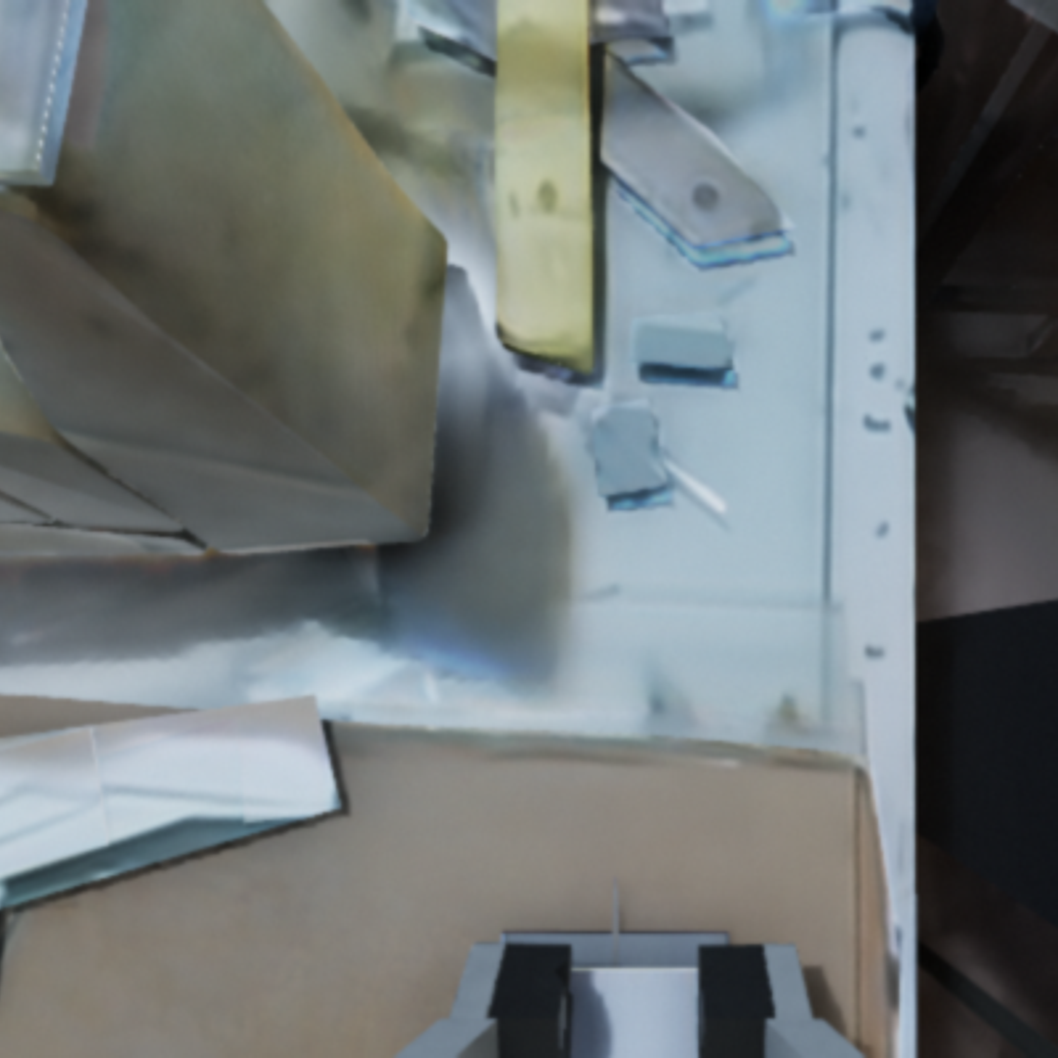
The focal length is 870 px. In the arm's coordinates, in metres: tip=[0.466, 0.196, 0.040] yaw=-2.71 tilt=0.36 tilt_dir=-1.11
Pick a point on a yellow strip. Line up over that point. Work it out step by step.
Yellow strip: pixel (554, 130)
Where the gripper would land: (638, 939)
Gap right in the image ≈ -0.017 m
Gap up in the image ≈ 0.153 m
Image right, in the arm's axes = (cos(yaw), sin(yaw)) = (cos(-2.71), sin(-2.71)) = (-0.908, -0.418)
Image up, in the arm's axes = (-sin(yaw), cos(yaw)) = (0.418, -0.908)
Move = gap right × image right + gap up × image up = -0.017 × (-0.908, -0.418) + 0.153 × (0.418, -0.908) = (0.079, -0.132) m
Target = tip + move = (0.466, 0.196) + (0.079, -0.132) = (0.545, 0.064) m
Distance to move = √(0.079² + (-0.132)²) = 0.154 m
Lined up to begin with (within 0.02 m)? 0.154 ≥ 0.02, so no
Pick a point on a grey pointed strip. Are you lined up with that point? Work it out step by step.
Grey pointed strip: pixel (702, 181)
Where the gripper would land: (638, 939)
Gap right in the image ≈ 0.012 m
Gap up in the image ≈ 0.144 m
Image right, in the arm's axes = (cos(yaw), sin(yaw)) = (cos(-2.71), sin(-2.71)) = (-0.908, -0.418)
Image up, in the arm's axes = (-sin(yaw), cos(yaw)) = (0.418, -0.908)
Move = gap right × image right + gap up × image up = 0.012 × (-0.908, -0.418) + 0.144 × (0.418, -0.908) = (0.049, -0.136) m
Target = tip + move = (0.466, 0.196) + (0.049, -0.136) = (0.515, 0.060) m
Distance to move = √(0.049² + (-0.136)²) = 0.145 m
Lined up (within 0.02 m)? 0.145 ≥ 0.02, so no
